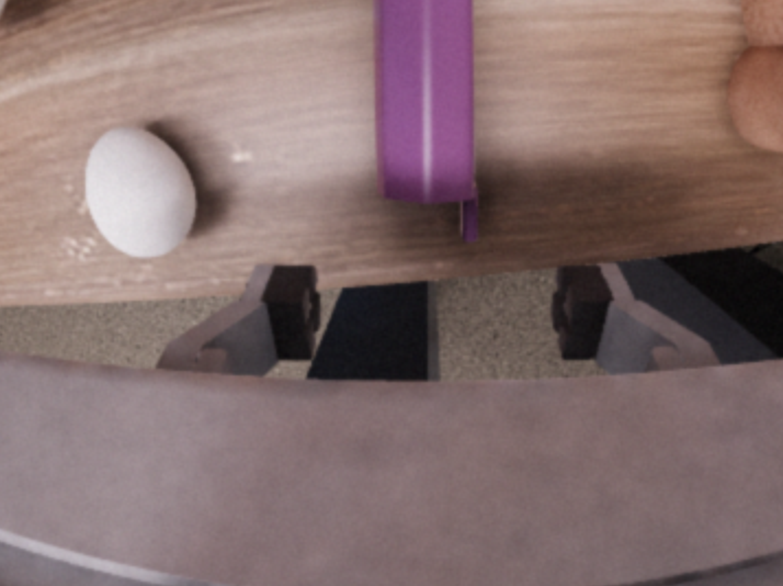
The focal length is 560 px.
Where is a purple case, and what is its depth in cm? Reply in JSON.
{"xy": [441, 38], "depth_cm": 18.7}
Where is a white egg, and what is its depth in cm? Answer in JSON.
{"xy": [137, 213], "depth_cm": 18.8}
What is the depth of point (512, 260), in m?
0.236
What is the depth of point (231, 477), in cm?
6.8
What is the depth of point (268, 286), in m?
0.122
